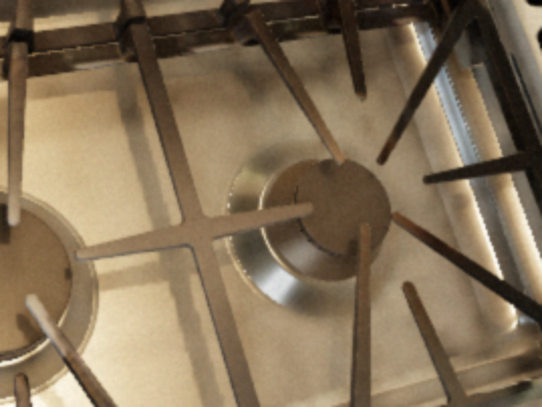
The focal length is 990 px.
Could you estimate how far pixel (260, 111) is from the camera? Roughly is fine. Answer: 28 in from the camera.
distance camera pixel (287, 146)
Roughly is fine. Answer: Depth: 28 in.
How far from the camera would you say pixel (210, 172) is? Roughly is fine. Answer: Its depth is about 27 in.
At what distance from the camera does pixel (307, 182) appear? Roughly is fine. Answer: Roughly 26 in from the viewpoint.
